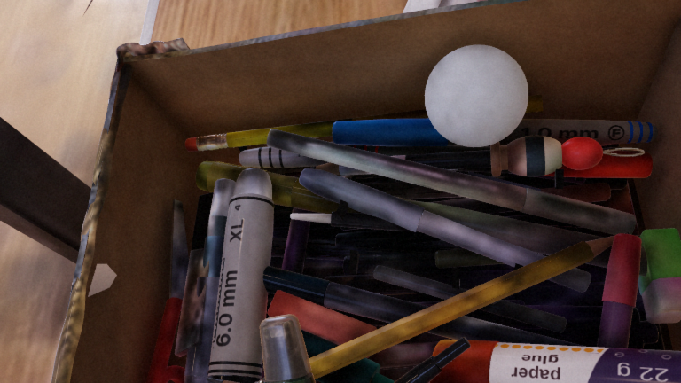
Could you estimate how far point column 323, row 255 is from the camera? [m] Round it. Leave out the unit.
0.28
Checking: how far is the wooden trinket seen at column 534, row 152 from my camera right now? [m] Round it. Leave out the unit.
0.23
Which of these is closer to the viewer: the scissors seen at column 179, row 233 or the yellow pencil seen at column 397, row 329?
yellow pencil
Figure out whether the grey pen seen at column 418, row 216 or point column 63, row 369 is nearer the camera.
point column 63, row 369
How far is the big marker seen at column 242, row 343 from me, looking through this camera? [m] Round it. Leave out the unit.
0.23
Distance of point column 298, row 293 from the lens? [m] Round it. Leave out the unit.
0.24
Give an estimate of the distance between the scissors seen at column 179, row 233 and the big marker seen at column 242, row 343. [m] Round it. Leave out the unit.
0.07
